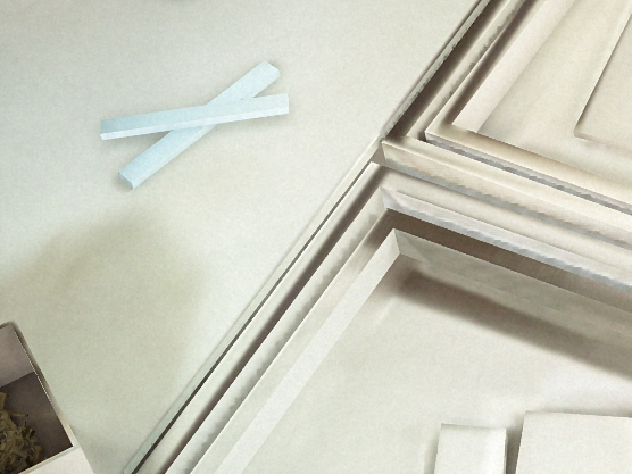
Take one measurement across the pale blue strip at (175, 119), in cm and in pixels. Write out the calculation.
Real size ≈ 12.1 cm
Endpoints: (100, 130), (288, 103)
Size in the image = √((288 − 100)² + (130 − 103)²) = 190 px
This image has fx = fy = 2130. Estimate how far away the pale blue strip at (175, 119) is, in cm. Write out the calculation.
Depth = focal length × real size ÷ size in the image = 2130 × 12.1 ÷ 190 = 135.6 cm
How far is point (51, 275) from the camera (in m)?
1.282
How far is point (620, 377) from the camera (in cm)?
120.4
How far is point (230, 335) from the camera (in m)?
1.236
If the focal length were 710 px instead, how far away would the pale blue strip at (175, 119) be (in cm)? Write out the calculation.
Depth = focal length × real size ÷ size in the image = 710 × 12.1 ÷ 190 = 45.2 cm
